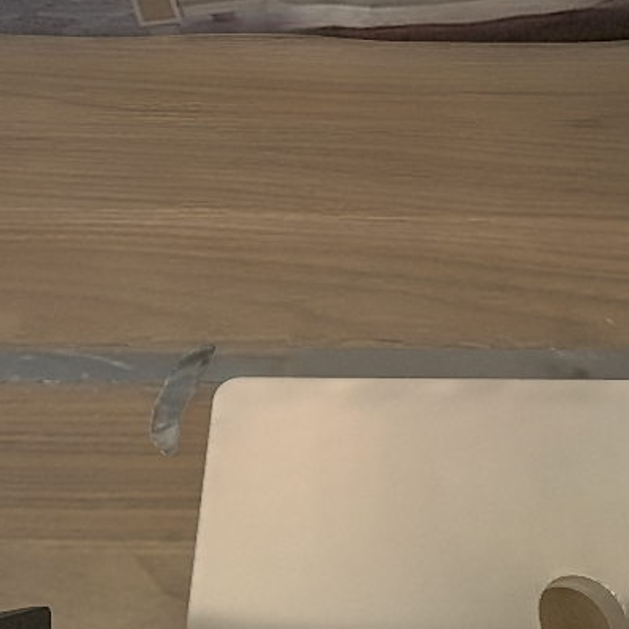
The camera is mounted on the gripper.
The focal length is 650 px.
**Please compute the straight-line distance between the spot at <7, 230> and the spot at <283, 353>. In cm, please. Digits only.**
16.6

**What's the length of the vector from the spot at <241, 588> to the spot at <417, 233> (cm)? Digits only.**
23.9

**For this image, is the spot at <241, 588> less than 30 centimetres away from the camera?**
Yep

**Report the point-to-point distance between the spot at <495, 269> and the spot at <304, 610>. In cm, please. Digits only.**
23.1

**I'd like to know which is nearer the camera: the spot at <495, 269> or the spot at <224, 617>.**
spot at <224, 617>

